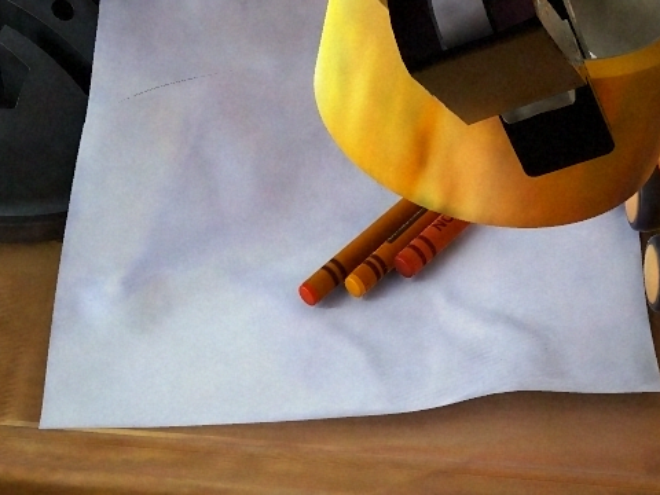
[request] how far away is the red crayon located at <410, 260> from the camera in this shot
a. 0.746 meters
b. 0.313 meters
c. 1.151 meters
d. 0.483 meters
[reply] a.
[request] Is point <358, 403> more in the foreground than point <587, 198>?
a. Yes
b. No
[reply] b.
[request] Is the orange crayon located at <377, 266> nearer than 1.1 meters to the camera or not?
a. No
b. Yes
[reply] b.
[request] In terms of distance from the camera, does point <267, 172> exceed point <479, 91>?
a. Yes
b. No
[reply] a.
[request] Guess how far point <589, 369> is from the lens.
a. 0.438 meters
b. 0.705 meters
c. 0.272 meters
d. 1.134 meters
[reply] b.
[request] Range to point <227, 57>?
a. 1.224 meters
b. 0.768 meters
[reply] b.
